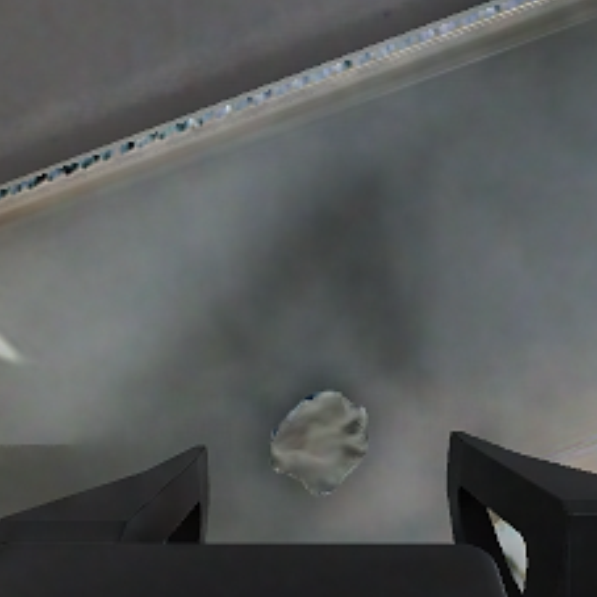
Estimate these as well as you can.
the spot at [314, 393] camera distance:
20.6 cm.
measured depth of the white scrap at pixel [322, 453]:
20.9 cm.
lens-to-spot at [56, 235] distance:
18.7 cm.
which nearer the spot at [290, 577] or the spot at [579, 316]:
The spot at [290, 577].
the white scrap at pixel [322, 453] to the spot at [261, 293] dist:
4.3 cm.
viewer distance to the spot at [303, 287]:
19.3 cm.
